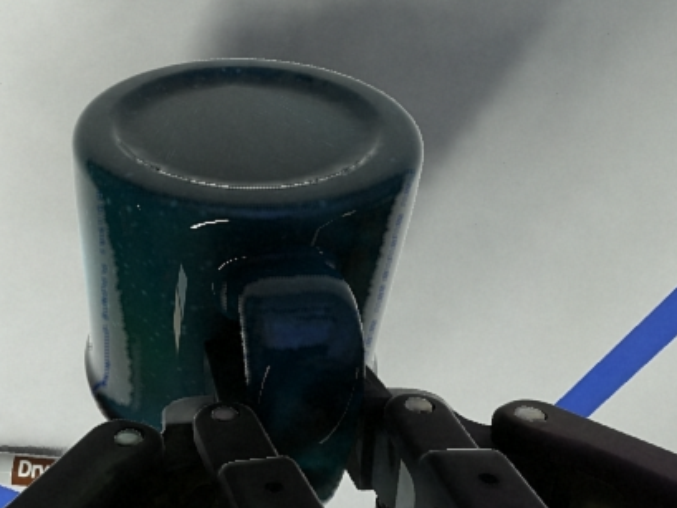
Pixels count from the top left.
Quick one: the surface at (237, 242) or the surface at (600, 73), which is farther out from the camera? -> the surface at (600, 73)
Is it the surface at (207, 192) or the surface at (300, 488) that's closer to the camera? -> the surface at (300, 488)
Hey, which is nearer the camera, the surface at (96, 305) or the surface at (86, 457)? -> the surface at (86, 457)
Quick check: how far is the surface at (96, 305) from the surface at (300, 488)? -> 10.7 centimetres
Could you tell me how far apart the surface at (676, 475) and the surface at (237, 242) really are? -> 8.7 centimetres
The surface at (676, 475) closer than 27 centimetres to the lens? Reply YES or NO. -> YES
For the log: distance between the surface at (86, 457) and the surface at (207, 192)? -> 6.7 centimetres
